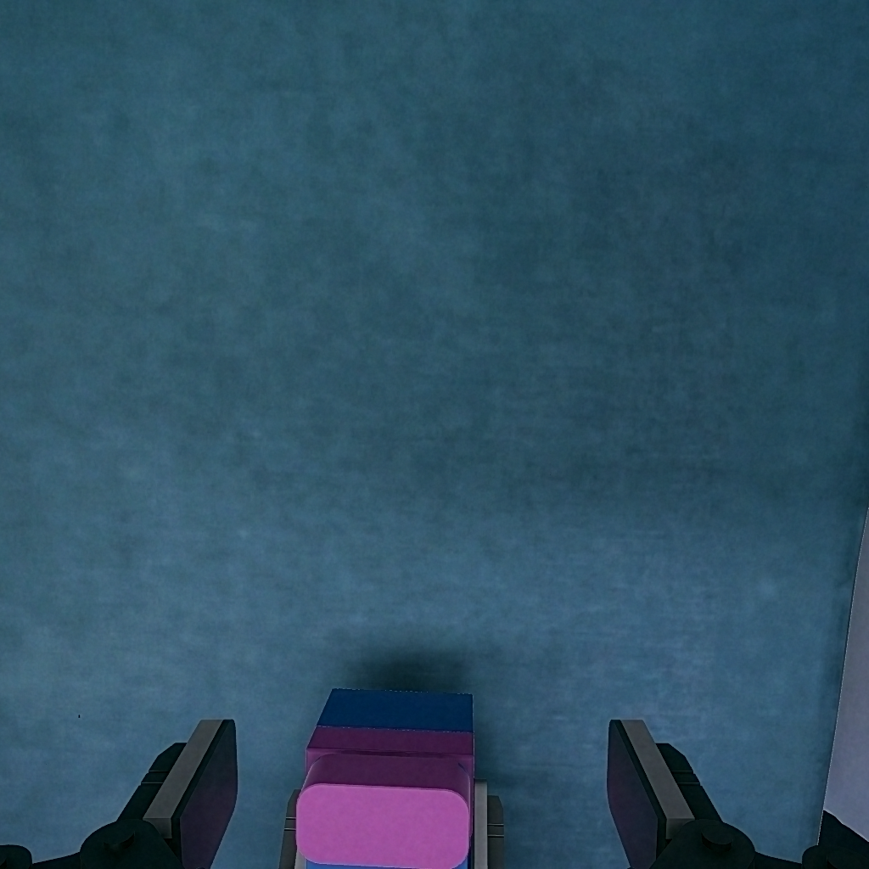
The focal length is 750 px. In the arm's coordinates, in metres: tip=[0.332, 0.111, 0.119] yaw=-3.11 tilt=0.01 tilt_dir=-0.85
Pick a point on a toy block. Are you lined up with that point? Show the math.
Toy block: at (394, 702)
Where the gripper would land: (430, 541)
Error right in the image ≈ -0.015 m
Error up in the image ≈ -0.061 m
Image right, in the arm's axes = (cos(yaw), sin(yaw)) = (cos(-3.11), sin(-3.11)) = (-1.000, -0.032)
Image up, in the arm's axes = (-sin(yaw), cos(yaw)) = (0.032, -1.000)
Move = error right × image right + error up × image up = -0.015 × (-1.000, -0.032) + (-0.061) × (0.032, -1.000) = (0.013, 0.061) m
Goal = tip + move = (0.332, 0.111) + (0.013, 0.061) = (0.345, 0.172) m
Length of the move = √(0.013² + 0.061²) = 0.062 m
Lined up (within 0.02 m)? 0.062 ≥ 0.02, so no
